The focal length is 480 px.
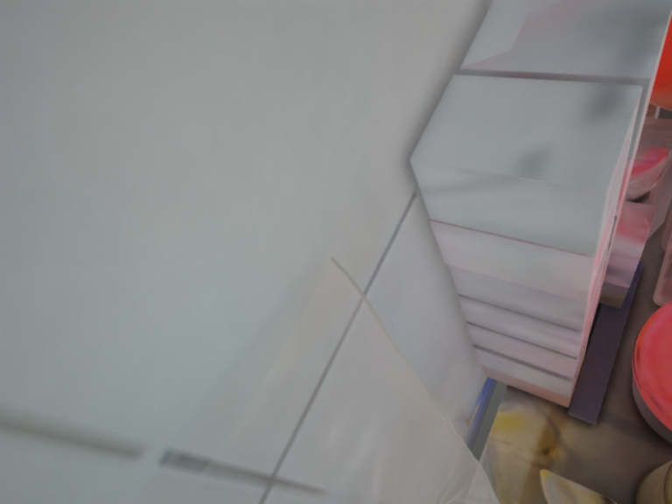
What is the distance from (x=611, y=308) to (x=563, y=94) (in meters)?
0.369

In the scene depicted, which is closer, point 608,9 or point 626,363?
point 608,9

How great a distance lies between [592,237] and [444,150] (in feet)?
0.247

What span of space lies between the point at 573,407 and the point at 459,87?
0.371 m

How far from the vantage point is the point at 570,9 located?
9.20 inches

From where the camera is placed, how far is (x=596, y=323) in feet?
1.636

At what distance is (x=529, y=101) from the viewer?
0.706 feet

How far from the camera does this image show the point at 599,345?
48.6 centimetres

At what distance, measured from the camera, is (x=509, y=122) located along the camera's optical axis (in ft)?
0.700

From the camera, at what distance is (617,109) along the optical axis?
197mm

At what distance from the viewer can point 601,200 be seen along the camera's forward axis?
7.34 inches

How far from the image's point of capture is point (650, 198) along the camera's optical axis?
45.5 cm

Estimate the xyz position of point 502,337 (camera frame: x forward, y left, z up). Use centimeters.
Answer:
(37.8, -13.2, -6.8)

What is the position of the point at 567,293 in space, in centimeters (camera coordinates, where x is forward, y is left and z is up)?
(26.3, -12.8, -2.3)

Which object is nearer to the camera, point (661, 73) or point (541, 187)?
point (541, 187)

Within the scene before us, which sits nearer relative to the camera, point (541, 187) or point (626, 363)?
point (541, 187)
